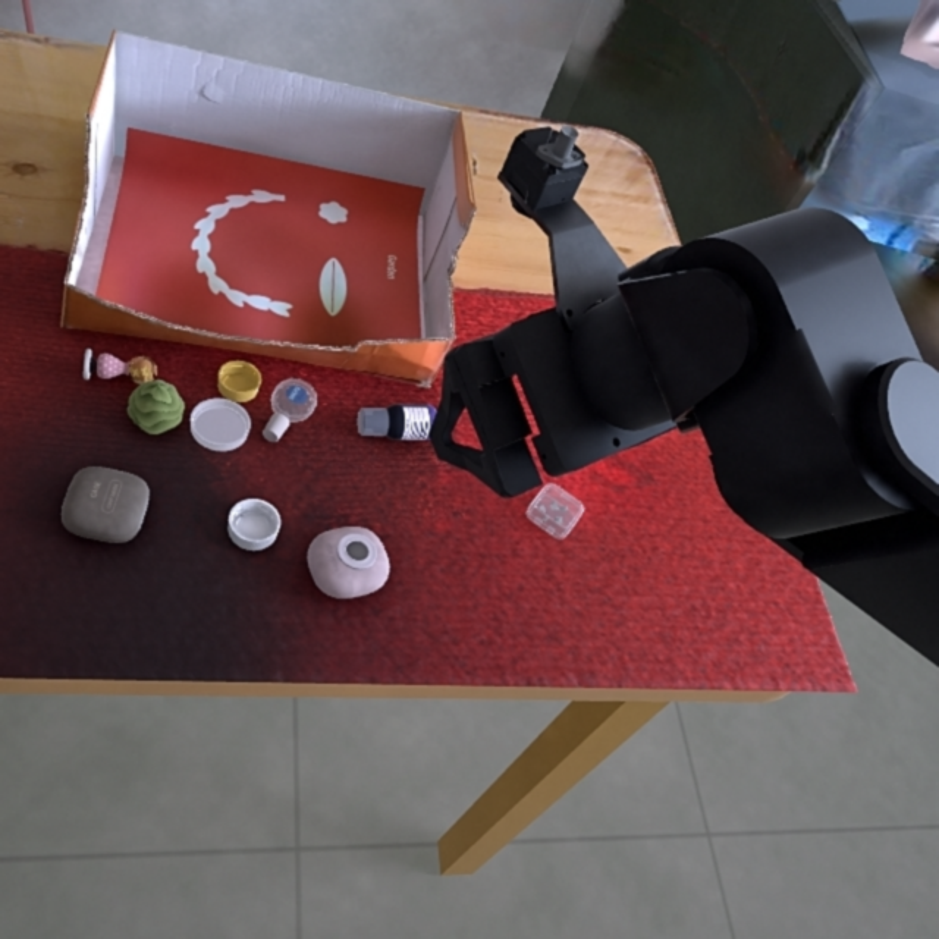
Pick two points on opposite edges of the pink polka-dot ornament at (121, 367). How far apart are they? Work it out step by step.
Physical size: about 5.0 cm
Edge pixels: (83, 364), (156, 370)
Size in the image = sqrt((156 - 83)^2 + (370 - 364)^2) = 73 px
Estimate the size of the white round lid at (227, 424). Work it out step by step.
Physical size: about 4.3 cm
Edge pixels: (190, 424), (250, 424)
Size in the image = 250 - 190 = 60 px
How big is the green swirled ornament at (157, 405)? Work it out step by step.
Physical size: about 3.6 cm
Edge pixels: (132, 421), (177, 394)
Size in the image = sqrt((177 - 132)^2 + (421 - 394)^2) = 52 px
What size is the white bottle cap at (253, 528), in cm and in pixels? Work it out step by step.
Physical size: about 3.7 cm
Edge pixels: (253, 498), (253, 550)
Size in the image = 550 - 498 = 52 px
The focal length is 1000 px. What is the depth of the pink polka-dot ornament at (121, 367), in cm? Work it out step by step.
Distance = focal length * physical size / size in the image = 1000 * 5.0 / 73 = 68.5 cm
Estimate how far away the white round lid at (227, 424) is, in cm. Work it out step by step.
Distance = focal length * physical size / size in the image = 1000 * 4.3 / 60 = 71.7 cm
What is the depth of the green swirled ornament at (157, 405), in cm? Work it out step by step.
Distance = focal length * physical size / size in the image = 1000 * 3.6 / 52 = 69.2 cm
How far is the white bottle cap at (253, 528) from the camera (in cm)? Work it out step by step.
Distance = focal length * physical size / size in the image = 1000 * 3.7 / 52 = 71.2 cm
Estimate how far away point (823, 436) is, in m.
0.326
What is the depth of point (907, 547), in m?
0.344
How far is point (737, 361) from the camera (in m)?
0.333
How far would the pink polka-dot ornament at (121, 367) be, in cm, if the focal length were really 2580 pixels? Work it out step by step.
Distance = focal length * physical size / size in the image = 2580 * 5.0 / 73 = 176.7 cm
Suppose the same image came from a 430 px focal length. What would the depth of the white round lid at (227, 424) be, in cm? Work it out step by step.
Distance = focal length * physical size / size in the image = 430 * 4.3 / 60 = 30.8 cm
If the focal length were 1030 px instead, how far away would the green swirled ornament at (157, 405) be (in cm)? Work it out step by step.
Distance = focal length * physical size / size in the image = 1030 * 3.6 / 52 = 71.3 cm
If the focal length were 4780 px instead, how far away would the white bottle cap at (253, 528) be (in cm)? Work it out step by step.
Distance = focal length * physical size / size in the image = 4780 * 3.7 / 52 = 340.1 cm
